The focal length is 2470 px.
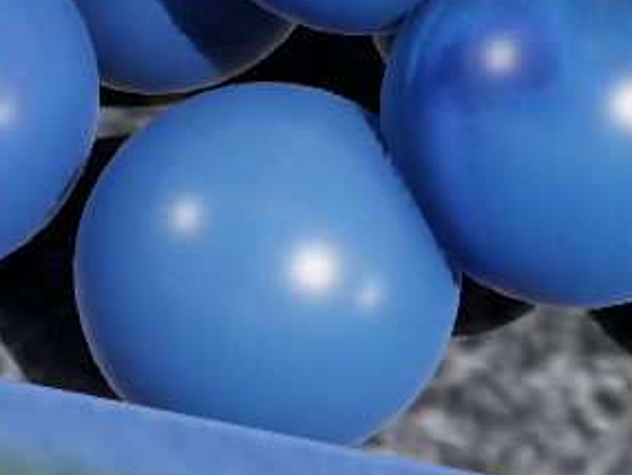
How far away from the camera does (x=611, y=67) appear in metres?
0.370

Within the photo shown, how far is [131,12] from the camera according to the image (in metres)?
0.425

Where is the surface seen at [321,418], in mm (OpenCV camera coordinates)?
(1, 28, 387)

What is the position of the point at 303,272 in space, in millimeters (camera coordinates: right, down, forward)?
(-2, 5, 377)

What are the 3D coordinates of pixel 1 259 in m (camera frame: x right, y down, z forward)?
(-0.056, 0.004, 0.437)

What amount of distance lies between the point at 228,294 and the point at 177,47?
0.069 m

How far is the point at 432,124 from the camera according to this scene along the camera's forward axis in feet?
1.249

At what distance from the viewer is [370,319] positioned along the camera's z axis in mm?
382

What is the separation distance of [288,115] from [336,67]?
0.268ft

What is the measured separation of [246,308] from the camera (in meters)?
0.377

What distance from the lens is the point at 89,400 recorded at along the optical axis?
30.4 centimetres

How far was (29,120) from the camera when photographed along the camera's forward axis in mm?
400

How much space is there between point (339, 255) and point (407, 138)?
0.022 m

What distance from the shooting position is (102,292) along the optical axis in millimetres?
389

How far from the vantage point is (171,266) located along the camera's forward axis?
38.0 cm
